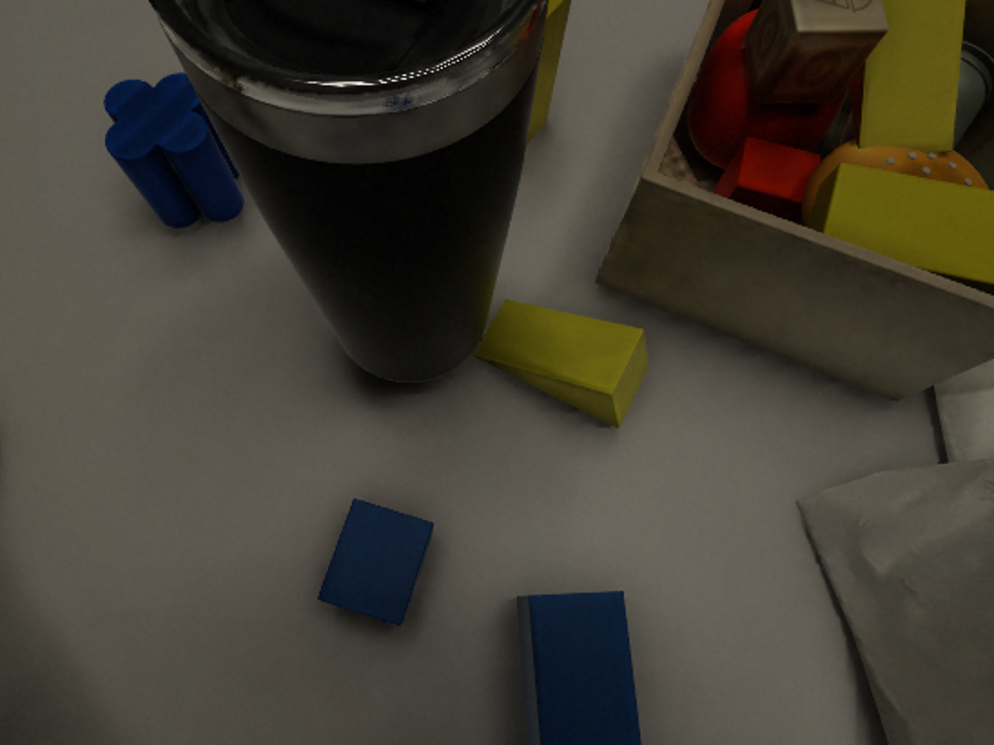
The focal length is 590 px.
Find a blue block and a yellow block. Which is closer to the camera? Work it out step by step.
Blue block: at (572, 664), depth ≈ 17.4 cm
Yellow block: at (604, 354), depth ≈ 21.0 cm
Depths: 17.4 < 21.0
Closer to the camera: blue block
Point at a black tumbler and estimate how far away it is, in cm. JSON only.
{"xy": [419, 193], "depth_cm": 11.3}
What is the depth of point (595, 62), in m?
0.274
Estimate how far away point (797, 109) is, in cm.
21.6
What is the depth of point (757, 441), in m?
0.226
